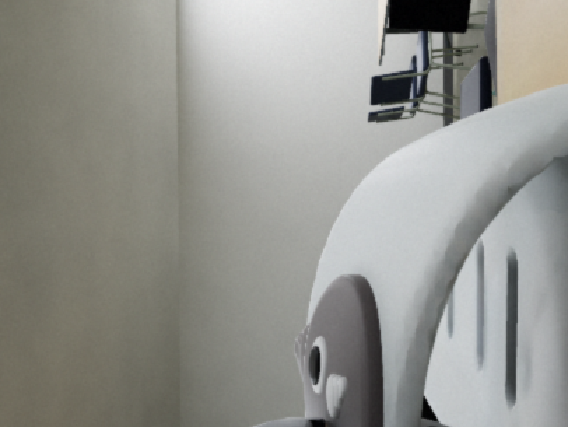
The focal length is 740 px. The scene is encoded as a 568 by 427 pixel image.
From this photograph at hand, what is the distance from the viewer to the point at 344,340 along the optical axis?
116 millimetres

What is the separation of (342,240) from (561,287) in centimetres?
4.1

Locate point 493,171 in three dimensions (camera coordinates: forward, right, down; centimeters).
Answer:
(9.7, 2.7, -0.5)

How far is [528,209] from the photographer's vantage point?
157 millimetres

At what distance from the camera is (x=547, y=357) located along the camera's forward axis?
0.14m

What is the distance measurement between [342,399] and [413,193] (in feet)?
0.11

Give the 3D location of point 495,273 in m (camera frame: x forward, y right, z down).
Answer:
(0.184, 0.053, 0.015)

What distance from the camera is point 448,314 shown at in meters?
0.25

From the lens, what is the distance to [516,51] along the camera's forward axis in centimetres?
116.5

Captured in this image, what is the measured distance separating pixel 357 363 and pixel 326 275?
36 mm

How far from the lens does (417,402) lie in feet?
0.33

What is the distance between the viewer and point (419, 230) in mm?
106

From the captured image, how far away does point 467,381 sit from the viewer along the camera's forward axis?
21.8 cm

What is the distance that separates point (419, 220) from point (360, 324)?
0.058 feet

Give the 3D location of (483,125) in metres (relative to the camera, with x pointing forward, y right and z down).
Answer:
(0.113, 0.030, -0.013)

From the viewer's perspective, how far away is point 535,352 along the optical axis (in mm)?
153
